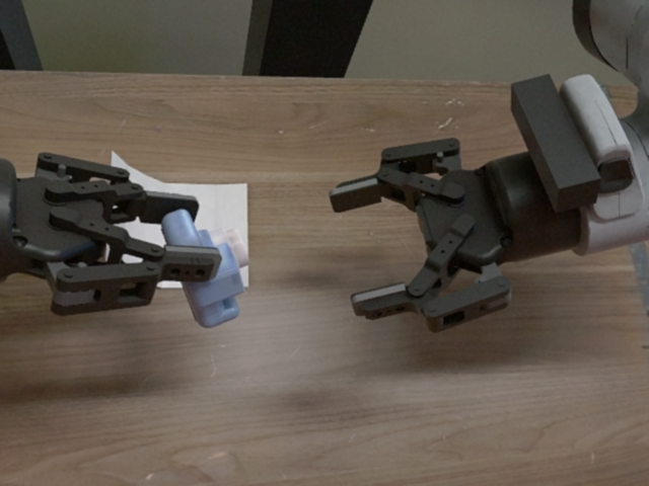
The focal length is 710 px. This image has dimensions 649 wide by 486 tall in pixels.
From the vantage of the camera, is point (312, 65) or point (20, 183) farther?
point (312, 65)

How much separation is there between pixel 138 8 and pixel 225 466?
143.0cm

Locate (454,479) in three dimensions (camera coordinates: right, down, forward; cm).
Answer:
(11.3, 20.6, 62.0)

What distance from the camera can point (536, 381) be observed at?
666mm

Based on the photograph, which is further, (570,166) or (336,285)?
(336,285)

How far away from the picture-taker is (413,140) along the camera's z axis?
73.2cm

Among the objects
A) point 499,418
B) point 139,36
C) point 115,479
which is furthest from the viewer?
point 139,36

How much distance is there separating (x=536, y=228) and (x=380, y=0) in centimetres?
155.6

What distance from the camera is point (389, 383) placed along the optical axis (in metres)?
0.638

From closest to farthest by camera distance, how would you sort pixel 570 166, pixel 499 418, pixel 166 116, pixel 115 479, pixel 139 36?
pixel 570 166 → pixel 115 479 → pixel 499 418 → pixel 166 116 → pixel 139 36

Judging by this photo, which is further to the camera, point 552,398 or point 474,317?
point 552,398

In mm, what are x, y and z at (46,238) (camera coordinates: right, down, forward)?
(-158, -3, 404)

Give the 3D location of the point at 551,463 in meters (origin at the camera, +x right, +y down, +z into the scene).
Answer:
(0.204, 0.199, 0.641)

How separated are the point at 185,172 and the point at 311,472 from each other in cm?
29.6

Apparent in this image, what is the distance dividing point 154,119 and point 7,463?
1.079 ft

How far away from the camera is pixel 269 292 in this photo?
64.7 centimetres

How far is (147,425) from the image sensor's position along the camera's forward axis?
587 mm

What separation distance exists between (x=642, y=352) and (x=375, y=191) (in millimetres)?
350

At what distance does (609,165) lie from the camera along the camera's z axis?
42.6cm

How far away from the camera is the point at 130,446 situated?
579mm

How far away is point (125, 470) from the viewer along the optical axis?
0.572m

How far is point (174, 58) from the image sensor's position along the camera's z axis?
1.712 meters

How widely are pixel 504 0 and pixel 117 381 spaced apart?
1724mm
